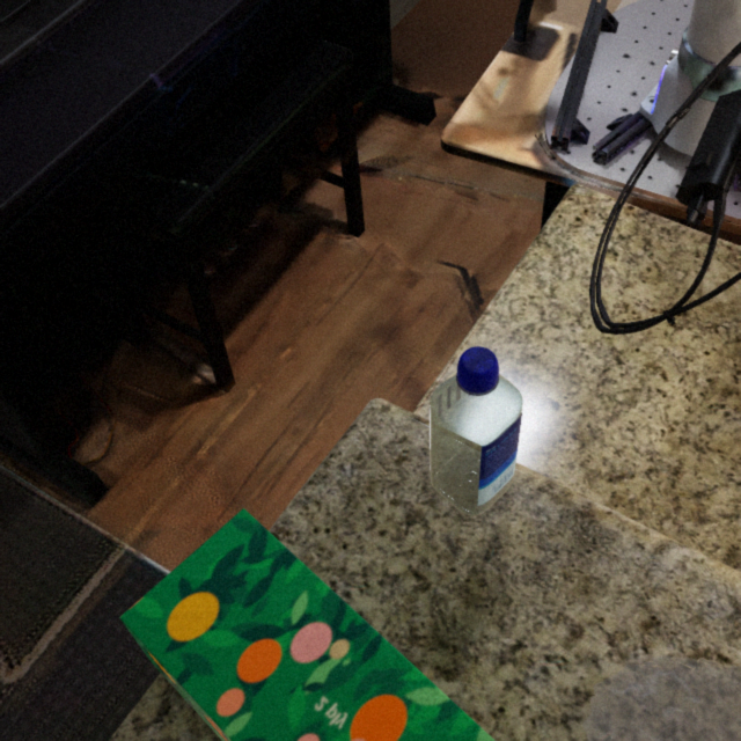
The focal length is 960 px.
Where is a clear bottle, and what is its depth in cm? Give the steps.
Location: (470, 447)
Opposite edges: (429, 438), (517, 448)
Size in pixels = √((517 − 429)² + (448 − 438)²) = 89 px
Real size ≈ 7.2 cm
Depth = focal length × real size / size in pixels = 960 × 7.2 / 89 = 77.7 cm
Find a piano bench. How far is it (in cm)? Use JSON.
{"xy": [212, 167], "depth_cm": 181.5}
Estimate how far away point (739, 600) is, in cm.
77.5
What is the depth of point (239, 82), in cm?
195.6
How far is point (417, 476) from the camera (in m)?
0.86
